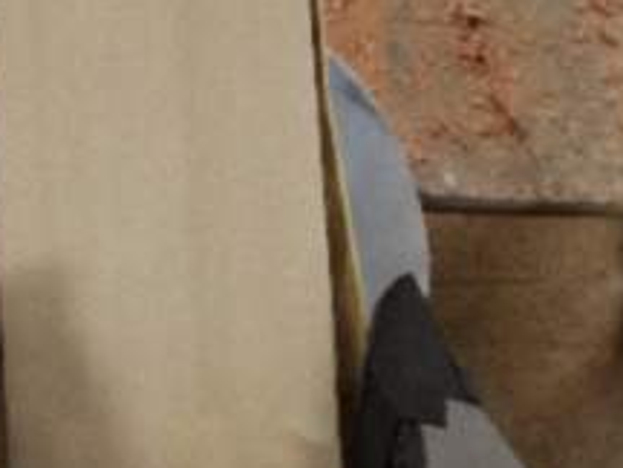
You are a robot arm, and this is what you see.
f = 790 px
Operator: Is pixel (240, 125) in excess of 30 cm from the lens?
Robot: No
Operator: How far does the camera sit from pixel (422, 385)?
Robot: 11.1 cm
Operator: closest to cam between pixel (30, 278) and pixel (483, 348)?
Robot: Pixel (30, 278)
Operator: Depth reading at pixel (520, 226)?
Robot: 161.6 cm
